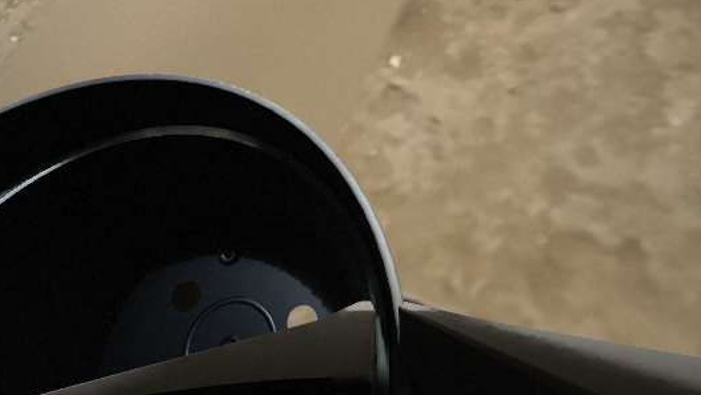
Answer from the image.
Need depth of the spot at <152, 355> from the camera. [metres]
0.140 m
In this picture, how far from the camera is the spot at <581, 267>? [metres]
0.276 m
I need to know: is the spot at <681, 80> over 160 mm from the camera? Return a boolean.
True
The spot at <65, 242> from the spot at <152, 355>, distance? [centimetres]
6.0 cm
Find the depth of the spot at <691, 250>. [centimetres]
26.9 cm
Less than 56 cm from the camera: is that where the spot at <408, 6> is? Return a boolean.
True
